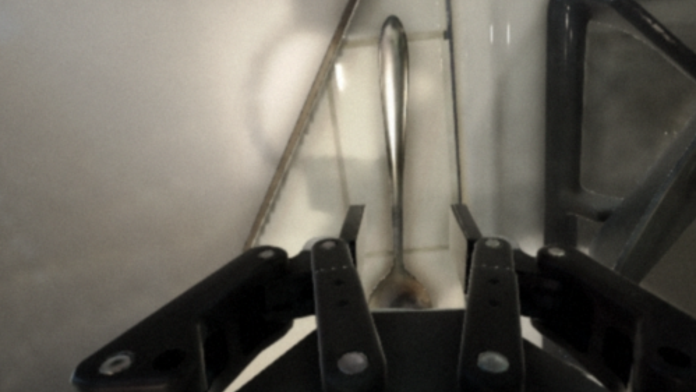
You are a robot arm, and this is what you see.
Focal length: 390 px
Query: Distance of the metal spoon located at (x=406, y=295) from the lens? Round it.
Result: 0.23 meters.
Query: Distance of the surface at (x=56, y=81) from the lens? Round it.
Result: 0.18 meters.
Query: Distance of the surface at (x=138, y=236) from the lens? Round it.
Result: 0.21 meters.
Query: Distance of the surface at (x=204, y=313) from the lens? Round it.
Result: 0.10 meters.
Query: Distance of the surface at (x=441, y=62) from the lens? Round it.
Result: 0.18 meters.
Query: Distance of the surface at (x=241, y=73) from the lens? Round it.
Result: 0.17 meters.
